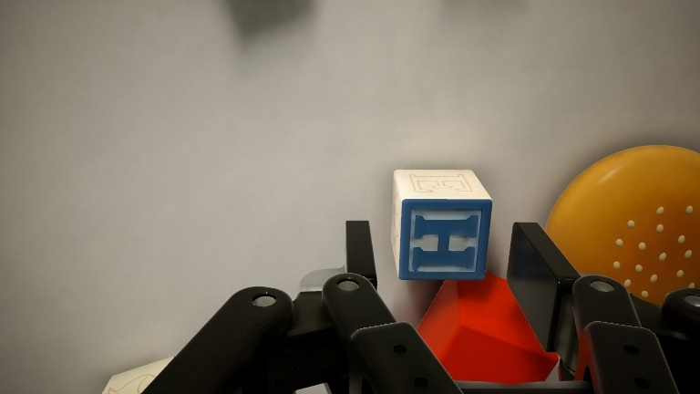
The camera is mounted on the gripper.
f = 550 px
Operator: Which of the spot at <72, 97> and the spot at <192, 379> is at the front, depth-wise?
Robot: the spot at <192, 379>
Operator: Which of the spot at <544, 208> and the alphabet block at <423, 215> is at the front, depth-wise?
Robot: the alphabet block at <423, 215>
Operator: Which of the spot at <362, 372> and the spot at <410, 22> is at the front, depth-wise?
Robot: the spot at <362, 372>
